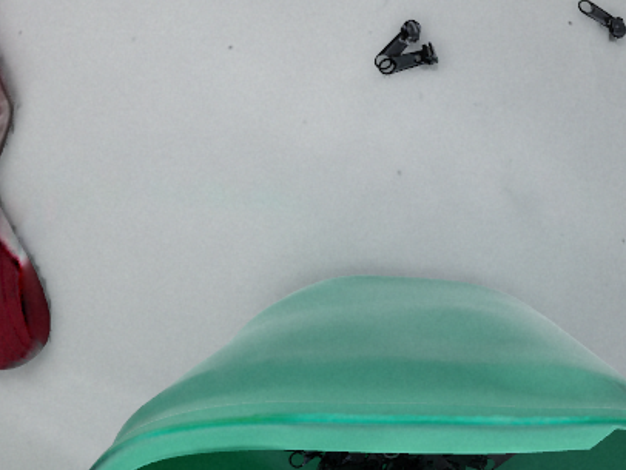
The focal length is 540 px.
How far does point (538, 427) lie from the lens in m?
0.102

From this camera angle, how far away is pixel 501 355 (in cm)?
14.1

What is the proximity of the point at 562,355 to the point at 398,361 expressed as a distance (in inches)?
2.02

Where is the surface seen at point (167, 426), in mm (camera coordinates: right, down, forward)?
(-33, 42, 112)

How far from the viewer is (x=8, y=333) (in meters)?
0.303

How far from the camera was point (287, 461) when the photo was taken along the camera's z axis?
287 millimetres

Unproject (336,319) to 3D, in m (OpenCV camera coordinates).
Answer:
(0.008, 0.029, 0.181)

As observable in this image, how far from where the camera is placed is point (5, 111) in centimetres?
30.0

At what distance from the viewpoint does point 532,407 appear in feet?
0.359

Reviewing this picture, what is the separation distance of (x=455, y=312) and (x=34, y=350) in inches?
10.40

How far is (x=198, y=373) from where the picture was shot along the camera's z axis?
146 mm

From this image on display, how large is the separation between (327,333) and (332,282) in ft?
0.324

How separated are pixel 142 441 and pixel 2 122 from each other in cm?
27.2

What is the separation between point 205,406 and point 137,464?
0.021m

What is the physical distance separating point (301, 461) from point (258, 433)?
0.206m

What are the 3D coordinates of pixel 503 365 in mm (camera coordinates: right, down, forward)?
(49, 35, 132)

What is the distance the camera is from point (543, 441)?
0.102 meters

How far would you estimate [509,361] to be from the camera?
0.444 feet
